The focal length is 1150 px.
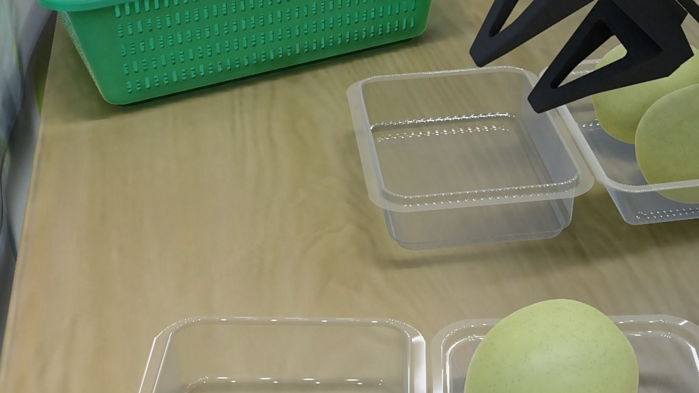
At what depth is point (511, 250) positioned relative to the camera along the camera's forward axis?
0.699 meters

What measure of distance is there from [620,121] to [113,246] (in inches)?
13.46

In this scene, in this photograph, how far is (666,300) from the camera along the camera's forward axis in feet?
2.124

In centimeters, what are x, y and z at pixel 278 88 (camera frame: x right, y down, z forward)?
(-5.7, -8.6, 91.6)

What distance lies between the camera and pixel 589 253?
691 mm

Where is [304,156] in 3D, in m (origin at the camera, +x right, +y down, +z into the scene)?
(-0.032, -0.029, 0.818)

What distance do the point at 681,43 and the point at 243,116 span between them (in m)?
0.378

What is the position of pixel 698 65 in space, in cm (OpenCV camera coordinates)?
(22.9, -8.6, 75.3)

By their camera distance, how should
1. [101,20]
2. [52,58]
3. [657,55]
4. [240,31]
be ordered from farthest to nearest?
1. [52,58]
2. [240,31]
3. [101,20]
4. [657,55]

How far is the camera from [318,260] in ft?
2.311

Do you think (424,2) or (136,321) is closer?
(136,321)

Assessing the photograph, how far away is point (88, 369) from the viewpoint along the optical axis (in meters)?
0.629

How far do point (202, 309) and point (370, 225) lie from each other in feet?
0.419

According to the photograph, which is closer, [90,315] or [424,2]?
[90,315]

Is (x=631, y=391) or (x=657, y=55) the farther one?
(x=657, y=55)

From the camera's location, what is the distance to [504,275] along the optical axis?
0.678m

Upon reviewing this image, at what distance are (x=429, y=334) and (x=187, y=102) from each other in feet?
1.158

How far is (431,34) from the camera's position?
0.987 metres

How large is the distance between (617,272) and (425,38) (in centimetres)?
36.8

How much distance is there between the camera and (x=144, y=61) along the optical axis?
96.2cm

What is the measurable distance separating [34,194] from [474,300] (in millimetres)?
327

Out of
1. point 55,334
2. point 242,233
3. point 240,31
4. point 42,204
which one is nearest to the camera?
point 55,334

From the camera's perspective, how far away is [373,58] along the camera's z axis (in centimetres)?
95.2
